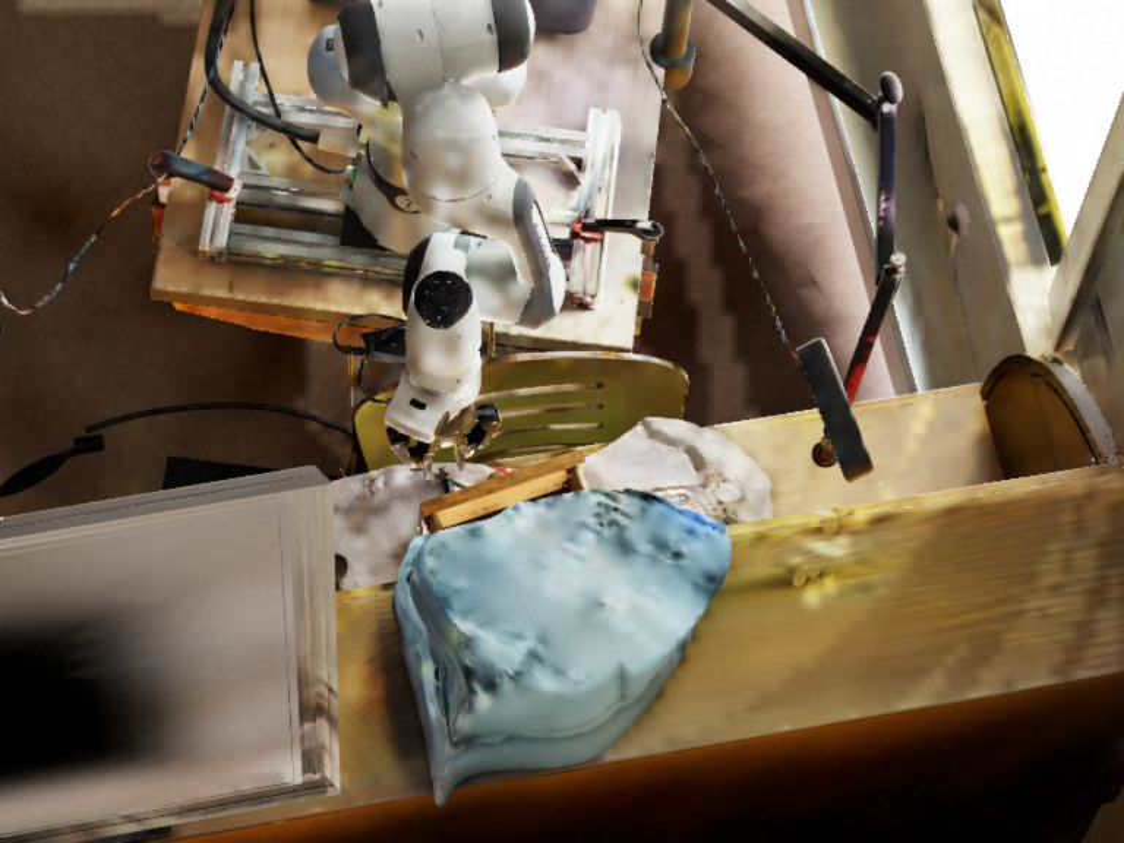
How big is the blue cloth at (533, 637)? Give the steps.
Physical size ≈ 35.7 cm
Opposite edges: (409, 678), (725, 575)
Size in pixels = √((725 - 409)² + (678 - 575)²) = 332 px
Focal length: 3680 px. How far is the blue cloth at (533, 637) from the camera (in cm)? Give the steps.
Depth = focal length × physical size / size in pixels = 3680 × 35.7 / 332 = 395.7 cm
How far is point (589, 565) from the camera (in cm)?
393.7
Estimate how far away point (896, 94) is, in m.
4.486
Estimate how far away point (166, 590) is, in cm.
324.2
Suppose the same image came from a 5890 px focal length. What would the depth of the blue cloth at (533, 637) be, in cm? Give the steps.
Depth = focal length × physical size / size in pixels = 5890 × 35.7 / 332 = 633.4 cm
